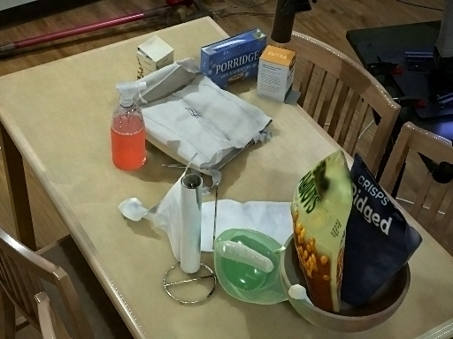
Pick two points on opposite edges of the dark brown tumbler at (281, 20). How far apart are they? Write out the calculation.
True size ~ 5.4 cm
Opposite edges: (273, 19), (293, 23)
Size in pixels = sqrt((293 - 273)**2 + (23 - 19)**2) = 20 px
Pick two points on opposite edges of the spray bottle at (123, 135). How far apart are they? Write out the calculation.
True size ~ 8.5 cm
Opposite edges: (110, 136), (145, 135)
Size in pixels = sqrt((145 - 110)**2 + (136 - 135)**2) = 35 px
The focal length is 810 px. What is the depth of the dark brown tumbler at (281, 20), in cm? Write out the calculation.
Depth = focal length * true size / size in pixels = 810 * 5.4 / 20 = 218.7 cm
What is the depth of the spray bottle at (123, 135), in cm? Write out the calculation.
Depth = focal length * true size / size in pixels = 810 * 8.5 / 35 = 196.7 cm
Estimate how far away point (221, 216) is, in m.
1.98
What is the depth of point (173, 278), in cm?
184.3
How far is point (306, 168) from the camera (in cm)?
212.7
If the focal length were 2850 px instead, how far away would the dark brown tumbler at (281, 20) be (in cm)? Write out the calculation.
Depth = focal length * true size / size in pixels = 2850 * 5.4 / 20 = 769.5 cm
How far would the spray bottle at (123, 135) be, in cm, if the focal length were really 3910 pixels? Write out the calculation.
Depth = focal length * true size / size in pixels = 3910 * 8.5 / 35 = 949.6 cm
